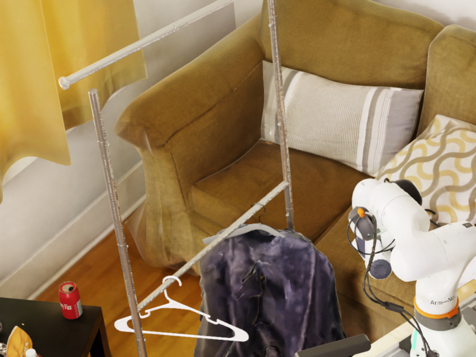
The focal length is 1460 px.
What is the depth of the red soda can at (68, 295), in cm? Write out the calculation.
Actual span ≈ 12.7 cm
Opposite edges: (66, 281), (74, 319)
Span in the image = √((74 - 66)² + (319 - 281)²) = 39 px
Depth = focal length × actual span / span in the image = 1460 × 12.7 / 39 = 475.4 cm
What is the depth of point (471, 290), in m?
4.257
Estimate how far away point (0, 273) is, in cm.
525.2
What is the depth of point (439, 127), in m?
4.941
